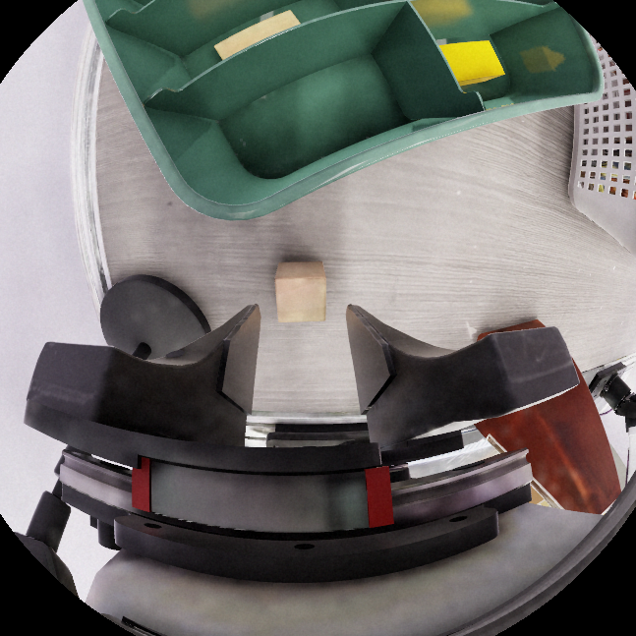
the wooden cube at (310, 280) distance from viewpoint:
14.9 centimeters.
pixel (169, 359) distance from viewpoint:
6.9 centimeters.
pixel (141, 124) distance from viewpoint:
5.6 centimeters.
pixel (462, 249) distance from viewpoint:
17.4 centimeters.
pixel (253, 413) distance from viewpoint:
26.0 centimeters.
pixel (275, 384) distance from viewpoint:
23.3 centimeters.
